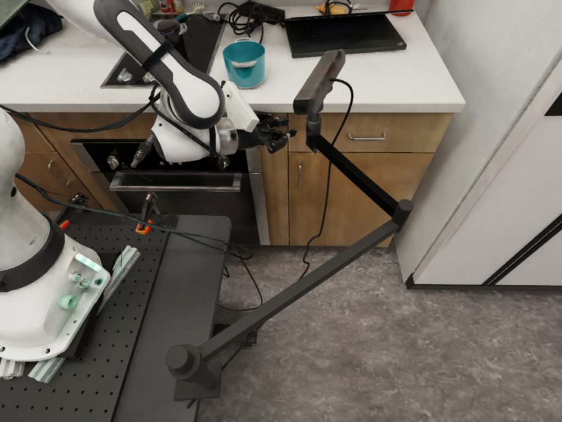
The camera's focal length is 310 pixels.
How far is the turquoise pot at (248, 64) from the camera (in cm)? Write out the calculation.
True size ≈ 10.9 cm
Opposite edges: (224, 63), (265, 62)
Size in the image = √((265 − 224)² + (63 − 62)²) = 41 px
Distance from the camera = focal length × true size / size in the image = 310 × 10.9 / 41 = 82.4 cm
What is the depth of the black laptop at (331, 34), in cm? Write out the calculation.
True size ≈ 35.9 cm
Opposite edges: (287, 38), (396, 30)
Size in the image = √((396 − 287)² + (38 − 30)²) = 109 px
Distance from the camera = focal length × true size / size in the image = 310 × 35.9 / 109 = 102.1 cm
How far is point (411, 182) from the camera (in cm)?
106.5
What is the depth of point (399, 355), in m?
1.247
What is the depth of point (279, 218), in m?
1.268
